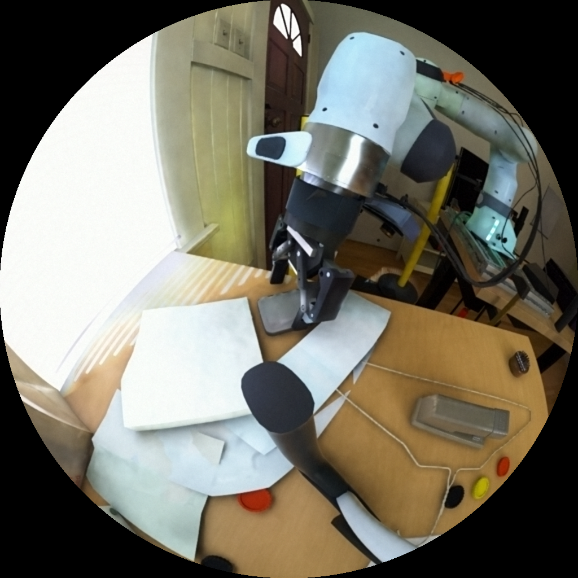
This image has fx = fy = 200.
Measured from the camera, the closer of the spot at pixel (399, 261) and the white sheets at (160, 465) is the white sheets at (160, 465).
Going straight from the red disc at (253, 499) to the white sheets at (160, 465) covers 3.9 inches.
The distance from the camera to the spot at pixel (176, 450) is 5.2 inches.
